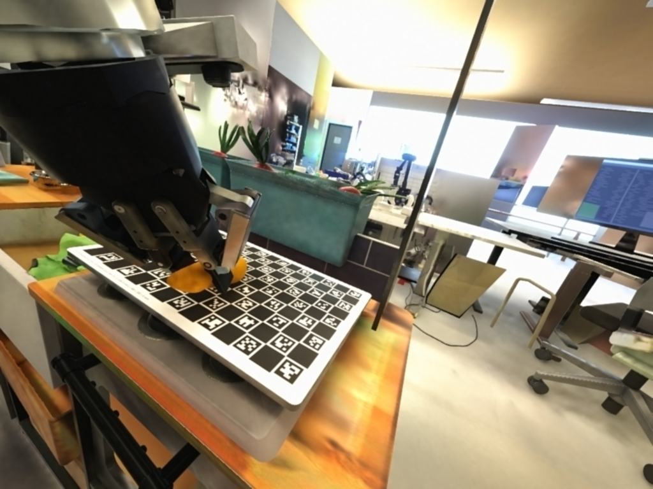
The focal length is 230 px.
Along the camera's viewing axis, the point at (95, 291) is 0.243 m out.
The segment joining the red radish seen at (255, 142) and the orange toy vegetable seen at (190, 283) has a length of 0.272 m.
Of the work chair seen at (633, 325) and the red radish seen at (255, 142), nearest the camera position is the red radish.
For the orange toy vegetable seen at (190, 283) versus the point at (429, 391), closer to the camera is the orange toy vegetable seen at (190, 283).
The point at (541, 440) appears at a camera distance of 0.841 m.
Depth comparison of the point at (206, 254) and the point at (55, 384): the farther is the point at (55, 384).
